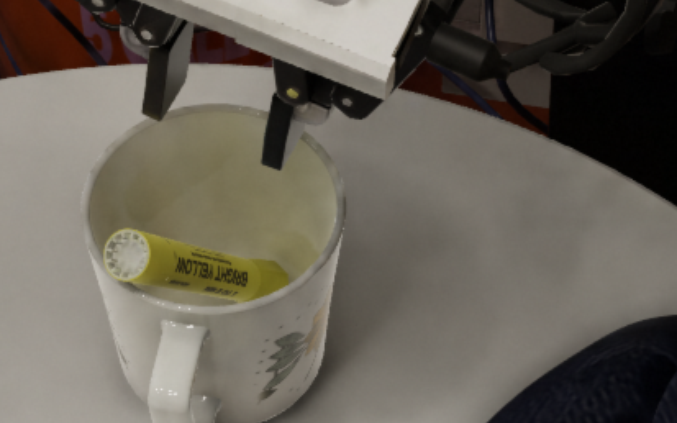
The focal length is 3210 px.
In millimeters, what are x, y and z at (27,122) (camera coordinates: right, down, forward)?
(-124, -36, 1281)

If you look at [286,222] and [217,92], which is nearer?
[286,222]

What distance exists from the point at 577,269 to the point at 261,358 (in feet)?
0.493

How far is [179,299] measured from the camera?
1214 millimetres

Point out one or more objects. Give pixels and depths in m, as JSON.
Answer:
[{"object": "yellow marker", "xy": [174, 268], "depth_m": 1.122}]

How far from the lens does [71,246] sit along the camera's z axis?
1242 mm

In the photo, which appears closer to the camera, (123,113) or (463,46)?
(463,46)

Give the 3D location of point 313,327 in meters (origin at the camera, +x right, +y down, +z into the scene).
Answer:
(-0.009, 0.042, 1.156)

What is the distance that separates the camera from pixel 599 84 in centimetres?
182.4

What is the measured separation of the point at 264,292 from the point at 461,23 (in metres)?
1.004

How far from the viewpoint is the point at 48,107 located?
4.217 ft

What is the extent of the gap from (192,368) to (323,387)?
10.2 centimetres

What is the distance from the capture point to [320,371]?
1204mm

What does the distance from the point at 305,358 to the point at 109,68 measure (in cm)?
18.8

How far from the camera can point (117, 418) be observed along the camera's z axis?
3.910 ft

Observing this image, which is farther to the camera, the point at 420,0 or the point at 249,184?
the point at 249,184

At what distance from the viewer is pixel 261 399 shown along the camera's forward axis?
1170 mm

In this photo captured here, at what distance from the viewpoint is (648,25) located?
2.856 feet
